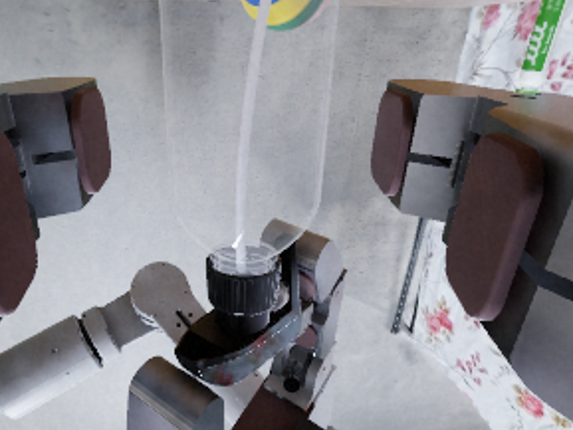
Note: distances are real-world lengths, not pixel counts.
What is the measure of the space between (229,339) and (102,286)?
0.917m

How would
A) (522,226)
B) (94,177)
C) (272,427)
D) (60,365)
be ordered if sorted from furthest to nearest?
1. (60,365)
2. (272,427)
3. (94,177)
4. (522,226)

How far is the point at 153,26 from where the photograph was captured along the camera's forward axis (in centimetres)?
78.0

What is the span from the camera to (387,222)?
1144mm

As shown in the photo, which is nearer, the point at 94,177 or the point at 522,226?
the point at 522,226

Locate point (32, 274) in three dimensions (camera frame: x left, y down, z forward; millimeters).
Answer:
(51, 12, 73)

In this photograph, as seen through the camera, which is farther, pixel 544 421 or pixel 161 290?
pixel 544 421

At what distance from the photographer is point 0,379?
472 millimetres

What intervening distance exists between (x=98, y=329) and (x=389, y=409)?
1.259 m

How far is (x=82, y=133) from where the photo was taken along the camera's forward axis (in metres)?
0.106

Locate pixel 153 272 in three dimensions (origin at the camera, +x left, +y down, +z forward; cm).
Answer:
(19.8, 8.6, 56.0)

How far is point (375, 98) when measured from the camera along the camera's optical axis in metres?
0.988

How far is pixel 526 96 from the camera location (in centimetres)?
9.9

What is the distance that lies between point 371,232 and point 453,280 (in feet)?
3.531

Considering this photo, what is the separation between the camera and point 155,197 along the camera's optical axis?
911 millimetres

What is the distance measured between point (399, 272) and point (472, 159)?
3.937 feet

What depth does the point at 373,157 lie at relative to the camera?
14.7cm
